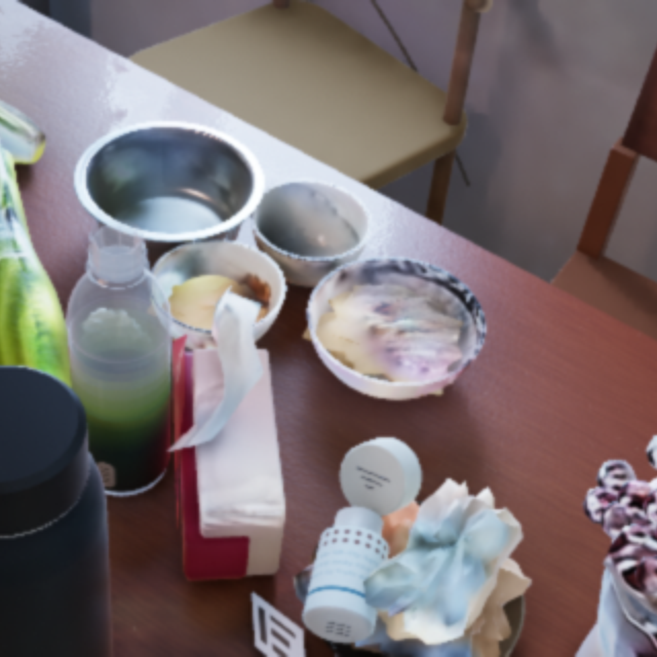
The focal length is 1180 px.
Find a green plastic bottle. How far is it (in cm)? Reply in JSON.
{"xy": [109, 317], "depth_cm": 77.0}
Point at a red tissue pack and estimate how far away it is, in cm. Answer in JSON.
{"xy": [245, 543], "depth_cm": 83.1}
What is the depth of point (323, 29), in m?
1.960
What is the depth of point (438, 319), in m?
1.028
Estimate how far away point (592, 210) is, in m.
1.609
